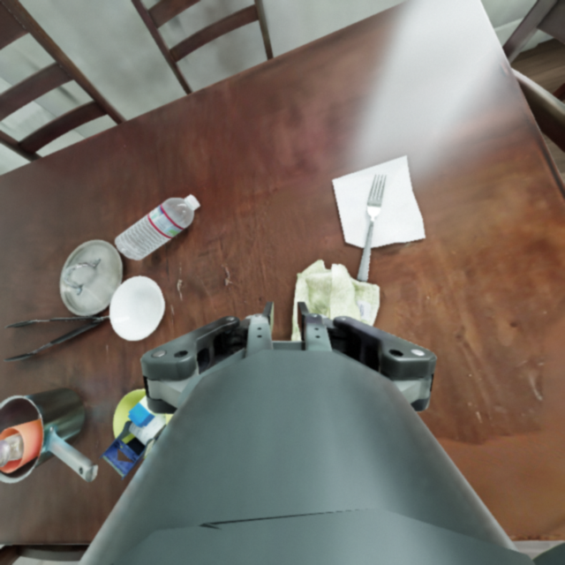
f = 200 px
Along the camera's viewing axis, the point at column 416, row 75 is 405 millimeters out.
The metal pot lid at column 98, row 262 lies at roughly 487 millimeters from the camera.
Measured point to point, the point at column 486, row 25 and the clear water bottle at column 177, row 211 are 722 millimeters apart.
The estimated distance from the metal pot lid at column 98, row 262 to the chair at column 12, row 21 is 645 millimeters.
Seen from the camera, of the white bowl at column 133, row 304 and the white paper at column 387, row 229 the further one is the white bowl.
Given the clear water bottle at column 177, row 211 and the chair at column 12, row 21, the farther one from the lens is the chair.
The depth of the point at column 486, row 25 is 391 millimeters.
